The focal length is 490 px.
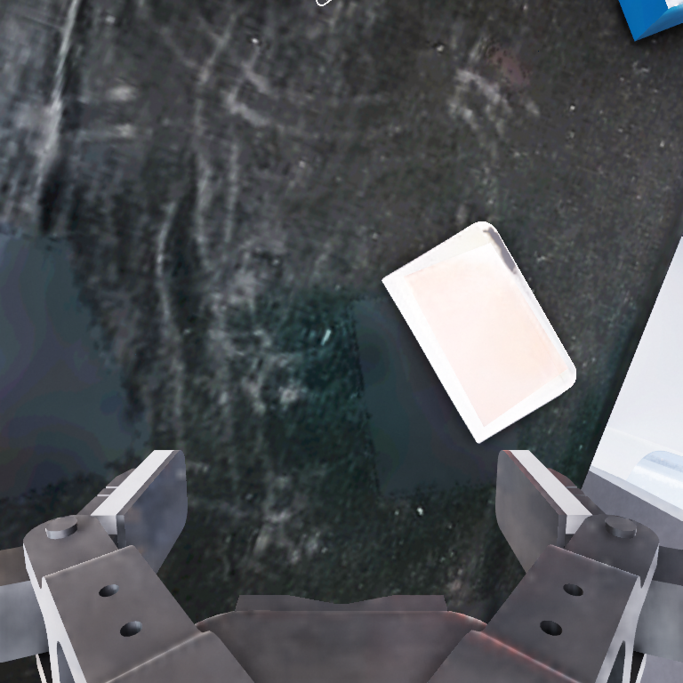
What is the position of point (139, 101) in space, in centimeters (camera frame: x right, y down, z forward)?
(-14.1, -16.7, 34.3)

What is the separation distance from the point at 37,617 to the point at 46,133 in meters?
0.359

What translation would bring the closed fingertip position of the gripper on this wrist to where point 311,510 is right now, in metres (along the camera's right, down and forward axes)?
(-0.021, 0.080, 0.201)

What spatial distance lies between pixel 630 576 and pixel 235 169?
334mm

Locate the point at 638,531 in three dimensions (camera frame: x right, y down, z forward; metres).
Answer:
(0.054, 0.034, 0.089)

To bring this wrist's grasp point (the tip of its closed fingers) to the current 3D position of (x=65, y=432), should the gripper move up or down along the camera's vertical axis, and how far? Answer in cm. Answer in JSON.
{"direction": "down", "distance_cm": 2.6}

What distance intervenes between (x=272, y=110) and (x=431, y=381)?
218 mm

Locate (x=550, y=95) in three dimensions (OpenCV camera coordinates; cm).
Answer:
(14.4, -16.9, 33.8)

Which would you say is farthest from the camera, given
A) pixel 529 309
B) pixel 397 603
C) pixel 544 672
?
pixel 529 309

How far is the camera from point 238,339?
34.2cm

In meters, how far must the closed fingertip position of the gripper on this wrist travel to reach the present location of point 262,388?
0.209

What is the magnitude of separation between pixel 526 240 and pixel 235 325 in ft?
0.690

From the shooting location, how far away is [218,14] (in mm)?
342

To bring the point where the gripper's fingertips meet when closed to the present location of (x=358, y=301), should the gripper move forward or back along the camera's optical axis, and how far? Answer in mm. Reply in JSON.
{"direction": "forward", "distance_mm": 200}

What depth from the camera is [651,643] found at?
0.277 ft

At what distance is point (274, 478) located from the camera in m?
0.342

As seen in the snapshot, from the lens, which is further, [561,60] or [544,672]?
[561,60]

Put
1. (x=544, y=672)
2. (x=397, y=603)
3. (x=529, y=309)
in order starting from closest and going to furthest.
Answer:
(x=544, y=672) < (x=397, y=603) < (x=529, y=309)

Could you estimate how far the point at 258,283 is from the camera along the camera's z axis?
0.342m

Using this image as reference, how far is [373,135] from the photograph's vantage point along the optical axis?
13.39 inches

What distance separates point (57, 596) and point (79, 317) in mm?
320

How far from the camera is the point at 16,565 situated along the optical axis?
0.285ft

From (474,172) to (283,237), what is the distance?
13.9 centimetres

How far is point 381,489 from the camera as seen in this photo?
1.118 ft

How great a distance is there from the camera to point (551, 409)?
0.339 m
